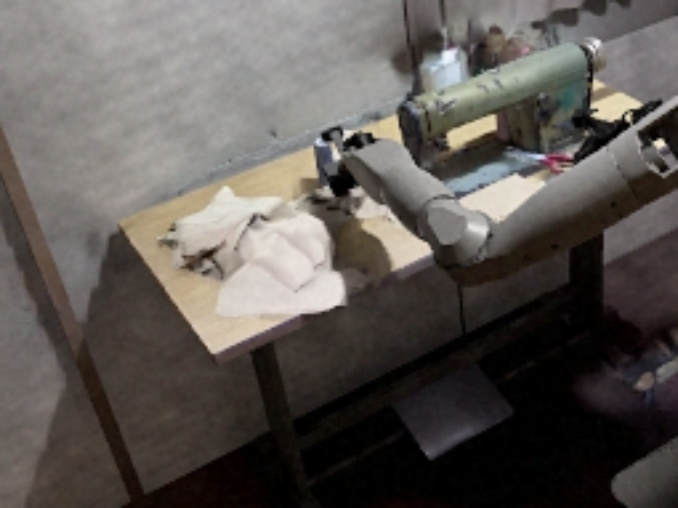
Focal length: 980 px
By my estimate, pixel (570, 243) is 1.51 meters from the camera.
By my estimate, pixel (325, 198) is 2.18 meters from the camera.
By my estimate, pixel (198, 248) is 2.02 meters from the camera.
By my estimate, pixel (283, 240) is 1.98 meters from the camera.
By my estimate, pixel (626, 168) is 1.45 meters from the camera.
By my estimate, pixel (378, 147) is 1.89 meters from the camera.
The distance from pixel (378, 147) to pixel (626, 168) is 0.57 meters.
